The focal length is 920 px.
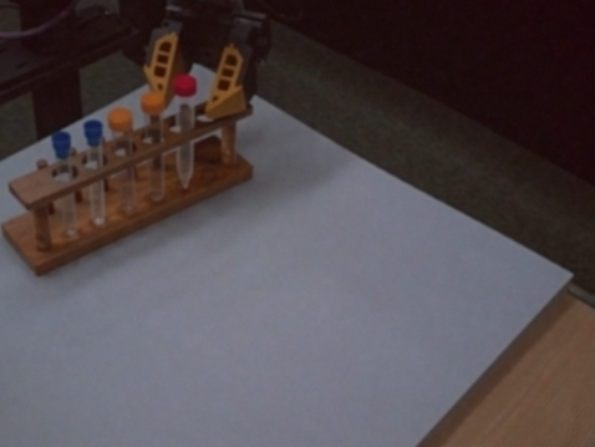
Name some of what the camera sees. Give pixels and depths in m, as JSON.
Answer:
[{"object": "red capped test tube", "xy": [182, 102], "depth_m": 0.807}, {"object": "blue capped test tube", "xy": [98, 197], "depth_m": 0.807}]

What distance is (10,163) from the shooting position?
35.89 inches

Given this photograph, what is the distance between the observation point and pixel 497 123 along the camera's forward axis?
1.830m

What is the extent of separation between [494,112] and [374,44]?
305 millimetres

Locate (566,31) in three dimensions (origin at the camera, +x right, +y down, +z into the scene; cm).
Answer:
(46.1, -32.8, 159.3)

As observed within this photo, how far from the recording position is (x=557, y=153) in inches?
69.11

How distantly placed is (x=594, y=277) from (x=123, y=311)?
1192 mm

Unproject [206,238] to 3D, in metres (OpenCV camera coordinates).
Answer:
(-0.085, 0.014, 0.852)

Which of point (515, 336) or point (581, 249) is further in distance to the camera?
point (581, 249)

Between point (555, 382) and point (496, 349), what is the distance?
6.0cm

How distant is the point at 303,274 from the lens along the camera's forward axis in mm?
826

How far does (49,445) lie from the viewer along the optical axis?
2.194 feet

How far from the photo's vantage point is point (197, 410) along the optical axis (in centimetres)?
70.4

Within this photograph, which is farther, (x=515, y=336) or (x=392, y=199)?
(x=392, y=199)

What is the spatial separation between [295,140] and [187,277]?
23.1 centimetres

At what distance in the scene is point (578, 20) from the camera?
1565 millimetres

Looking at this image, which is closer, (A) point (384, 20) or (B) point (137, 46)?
(A) point (384, 20)

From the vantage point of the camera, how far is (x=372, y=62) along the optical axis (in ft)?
6.510
